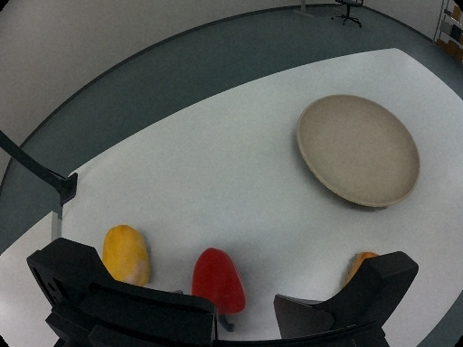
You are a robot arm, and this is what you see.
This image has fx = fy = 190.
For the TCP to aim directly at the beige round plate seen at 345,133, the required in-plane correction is 193 millimeters right and 129 millimeters up.
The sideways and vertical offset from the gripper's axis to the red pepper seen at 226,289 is 4 millimeters left and 24 millimeters down.
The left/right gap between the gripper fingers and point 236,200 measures 5 millimeters right.
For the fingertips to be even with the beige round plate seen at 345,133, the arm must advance 195 millimeters.
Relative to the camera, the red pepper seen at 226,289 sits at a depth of 170 millimeters.
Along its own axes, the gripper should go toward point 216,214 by 22 millimeters left and 10 millimeters up.
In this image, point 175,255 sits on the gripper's left.
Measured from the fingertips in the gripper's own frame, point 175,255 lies 79 millimeters left, 41 millimeters down and 107 millimeters forward.
